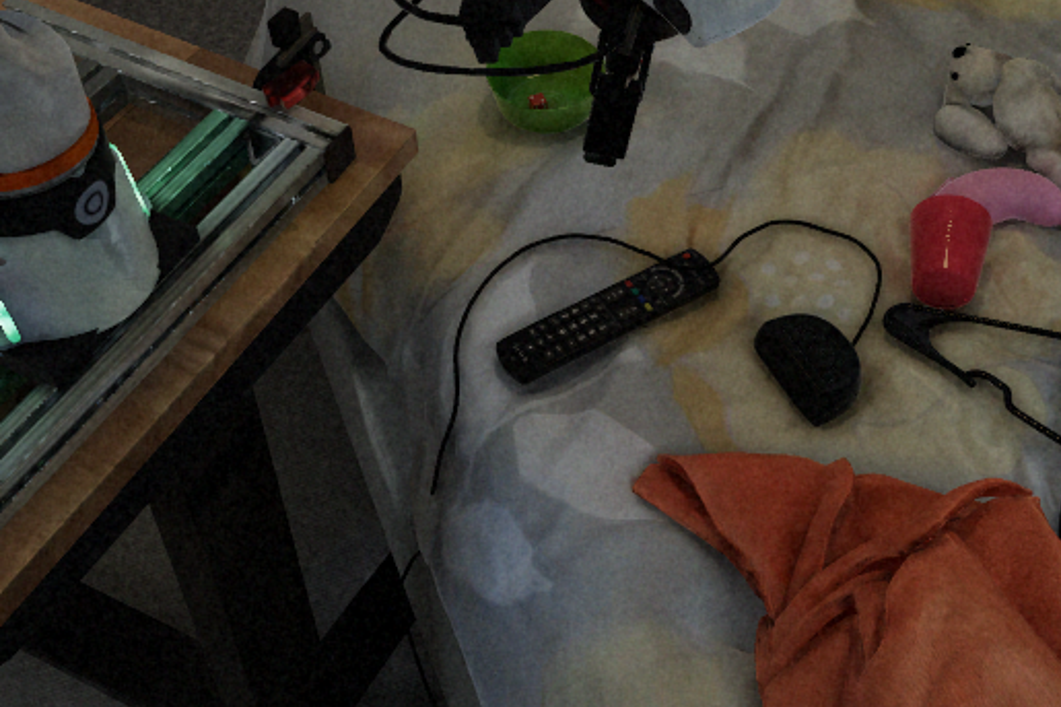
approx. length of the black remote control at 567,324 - 0.20 m
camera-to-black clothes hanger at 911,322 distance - 1.39 m
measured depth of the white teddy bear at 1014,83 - 1.55 m
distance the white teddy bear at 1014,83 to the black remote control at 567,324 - 0.52 m
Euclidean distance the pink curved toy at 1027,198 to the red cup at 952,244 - 0.14 m
